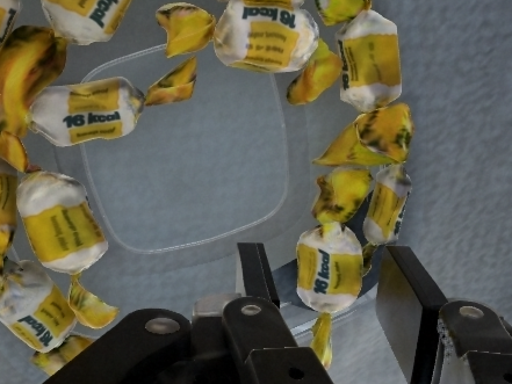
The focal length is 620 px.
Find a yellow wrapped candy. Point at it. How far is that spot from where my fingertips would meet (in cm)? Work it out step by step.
Where the fingertips would meet: at (321, 278), depth ≈ 17.3 cm
Yellow wrapped candy: at (329, 263), depth ≈ 17.2 cm
Ahead = object depth − fingertip depth = 17.2 − 17.3 = -0.1 cm
Right of the fingertips ≈ 0.2 cm
Down from the fingertips ≈ -0.4 cm
Total distance = √(ahead² + right² + down²) = √((-0.1)² + 0.2² + (-0.4)²) = 0.5 cm
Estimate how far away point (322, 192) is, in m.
0.181
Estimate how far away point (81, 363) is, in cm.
10.7
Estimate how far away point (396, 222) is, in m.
0.173
